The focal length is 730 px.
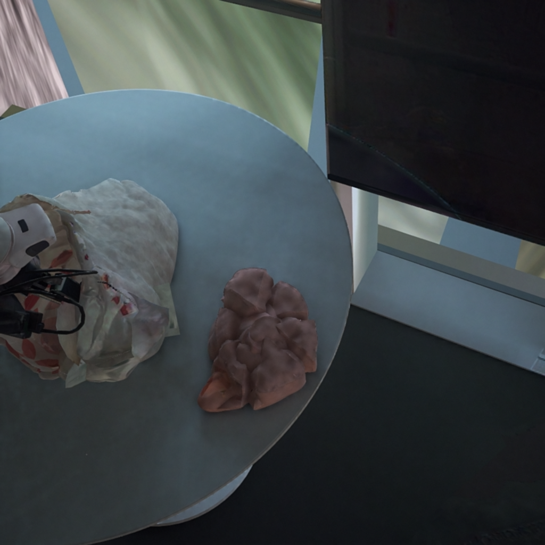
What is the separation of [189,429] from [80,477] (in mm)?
180

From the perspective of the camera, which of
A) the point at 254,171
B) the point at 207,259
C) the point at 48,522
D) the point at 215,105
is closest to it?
the point at 48,522

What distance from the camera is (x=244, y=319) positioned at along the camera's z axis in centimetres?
117.8

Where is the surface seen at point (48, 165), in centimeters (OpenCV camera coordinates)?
(-46.9, -22.4, 152.1)

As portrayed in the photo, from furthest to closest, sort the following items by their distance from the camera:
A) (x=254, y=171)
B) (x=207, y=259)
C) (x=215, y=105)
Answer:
(x=215, y=105), (x=254, y=171), (x=207, y=259)

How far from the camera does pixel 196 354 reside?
4.026ft

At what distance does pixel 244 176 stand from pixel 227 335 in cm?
40.5

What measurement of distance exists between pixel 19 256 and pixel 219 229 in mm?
472

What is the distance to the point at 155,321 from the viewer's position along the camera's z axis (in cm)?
111.6

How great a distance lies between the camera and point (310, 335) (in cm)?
115.0

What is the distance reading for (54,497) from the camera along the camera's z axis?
1.107m

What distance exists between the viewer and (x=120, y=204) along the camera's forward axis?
4.106ft

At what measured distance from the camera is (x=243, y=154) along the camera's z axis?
1486 mm

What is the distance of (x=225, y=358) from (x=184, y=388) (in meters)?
0.096

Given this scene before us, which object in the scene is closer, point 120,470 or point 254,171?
point 120,470

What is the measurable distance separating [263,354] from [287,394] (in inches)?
2.96

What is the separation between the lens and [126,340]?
1.112 metres

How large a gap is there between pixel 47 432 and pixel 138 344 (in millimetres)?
229

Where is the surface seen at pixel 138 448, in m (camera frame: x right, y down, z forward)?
(-0.210, 0.276, 1.140)

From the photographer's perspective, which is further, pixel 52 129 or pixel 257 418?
pixel 52 129

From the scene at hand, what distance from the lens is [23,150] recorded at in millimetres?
1555

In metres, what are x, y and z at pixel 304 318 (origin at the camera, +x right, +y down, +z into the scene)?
(0.053, 0.075, 1.201)

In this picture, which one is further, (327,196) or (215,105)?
(215,105)
